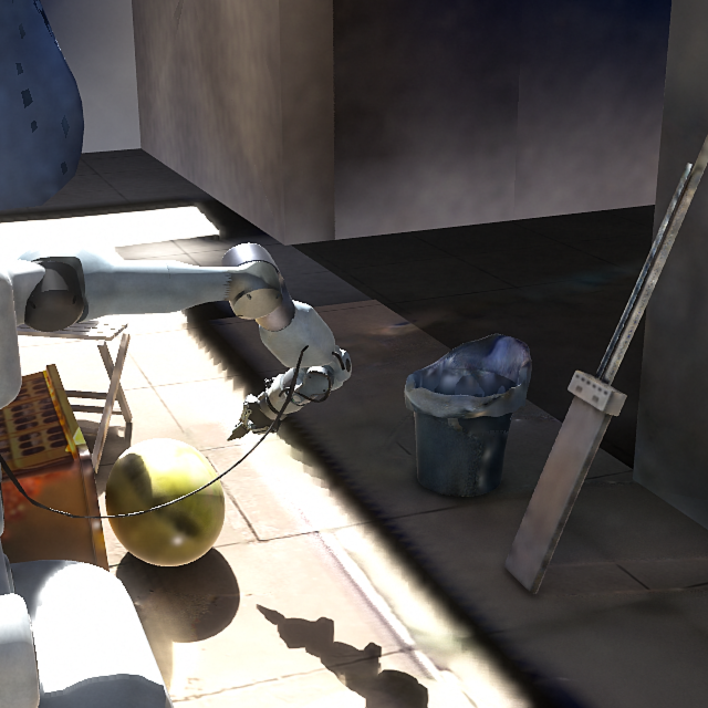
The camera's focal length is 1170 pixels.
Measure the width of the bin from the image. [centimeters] 25cm
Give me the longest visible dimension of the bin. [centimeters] 39cm
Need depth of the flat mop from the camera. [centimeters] 233cm
